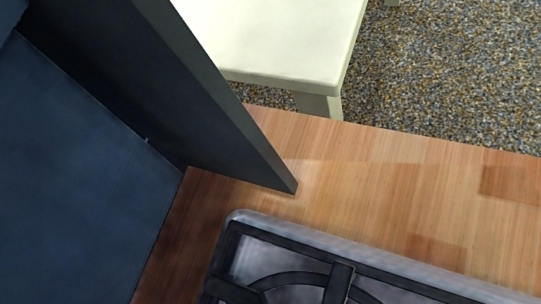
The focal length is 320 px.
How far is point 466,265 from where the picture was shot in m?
0.165

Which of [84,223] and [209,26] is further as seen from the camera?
[209,26]

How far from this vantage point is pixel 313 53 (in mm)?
281

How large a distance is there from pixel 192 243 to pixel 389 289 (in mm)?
120

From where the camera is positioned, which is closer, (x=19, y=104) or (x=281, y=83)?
(x=19, y=104)

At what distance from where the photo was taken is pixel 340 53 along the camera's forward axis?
275 millimetres

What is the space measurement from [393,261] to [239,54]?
222 millimetres

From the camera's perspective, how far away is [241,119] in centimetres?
11.6

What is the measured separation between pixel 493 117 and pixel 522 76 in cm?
12.0

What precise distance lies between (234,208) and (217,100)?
122 millimetres

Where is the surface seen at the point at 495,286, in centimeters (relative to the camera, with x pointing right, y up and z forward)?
(10.7, -6.4, 15.3)

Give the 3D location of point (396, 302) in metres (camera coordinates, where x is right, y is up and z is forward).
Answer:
(0.061, -0.074, 0.157)

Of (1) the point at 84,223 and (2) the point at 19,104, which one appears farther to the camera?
(1) the point at 84,223

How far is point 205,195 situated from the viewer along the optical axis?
218 millimetres

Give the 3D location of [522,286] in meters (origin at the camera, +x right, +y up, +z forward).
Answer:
(0.122, -0.065, 0.156)

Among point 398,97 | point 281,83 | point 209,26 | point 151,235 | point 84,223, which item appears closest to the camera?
point 84,223

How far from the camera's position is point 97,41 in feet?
0.283

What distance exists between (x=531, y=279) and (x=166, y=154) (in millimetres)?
208

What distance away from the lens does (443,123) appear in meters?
0.724

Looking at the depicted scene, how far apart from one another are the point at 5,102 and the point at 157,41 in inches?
1.57

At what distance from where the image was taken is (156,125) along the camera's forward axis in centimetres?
15.1

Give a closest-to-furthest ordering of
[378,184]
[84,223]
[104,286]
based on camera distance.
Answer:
1. [84,223]
2. [104,286]
3. [378,184]

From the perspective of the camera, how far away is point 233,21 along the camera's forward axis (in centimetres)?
32.0
